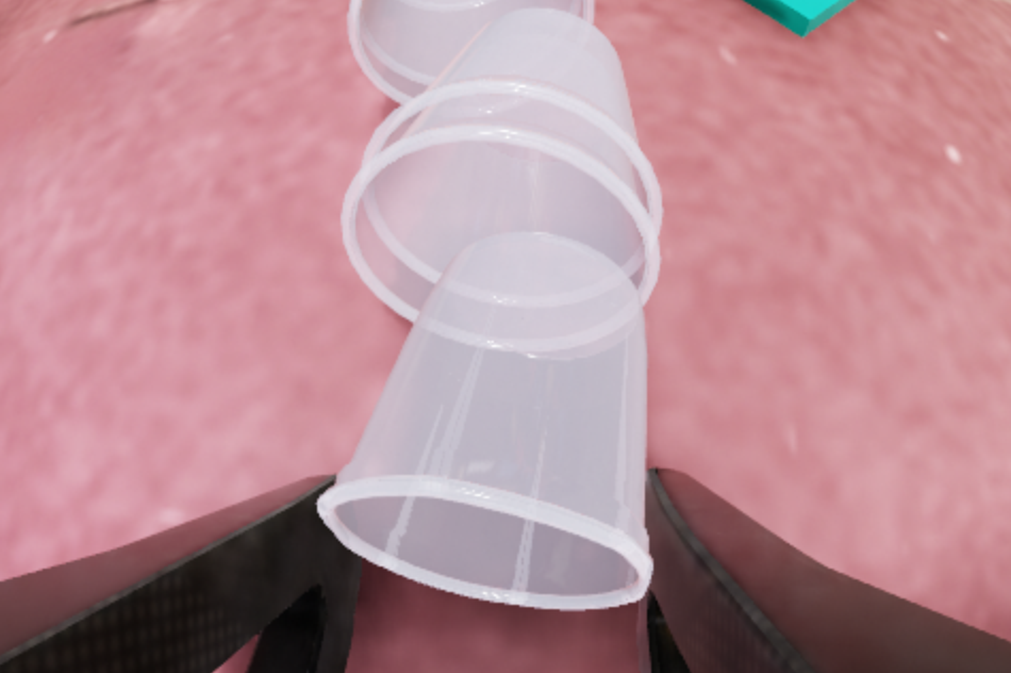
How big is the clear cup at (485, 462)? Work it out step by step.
Real size ≈ 4.6 cm
Edge pixels: (485, 236), (485, 600)
Size in pixels = 600 − 236 = 364 px
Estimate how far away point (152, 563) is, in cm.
4.1
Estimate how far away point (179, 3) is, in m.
0.127
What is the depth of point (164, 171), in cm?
11.0
